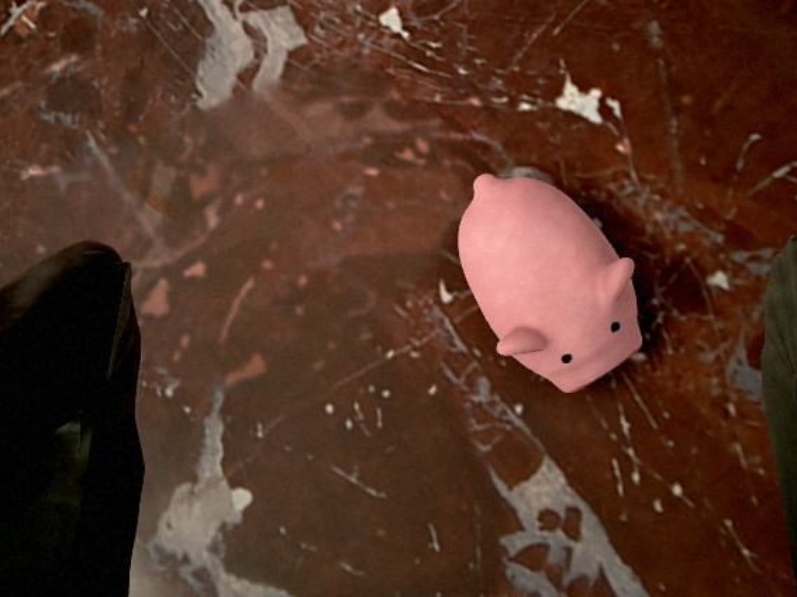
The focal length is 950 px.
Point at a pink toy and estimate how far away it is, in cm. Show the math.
Position in the image: (558, 306)
Edges: (467, 208), (622, 363)
Apparent size = sqrt((622 - 467)^2 + (363 - 208)^2) = 219 px
Actual size: about 4.5 cm
Distance from the camera = focal length * actual size / apparent size = 950 * 4.5 / 219 = 19.5 cm
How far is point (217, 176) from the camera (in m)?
0.227
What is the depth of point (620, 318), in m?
0.192
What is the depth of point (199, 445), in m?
0.218
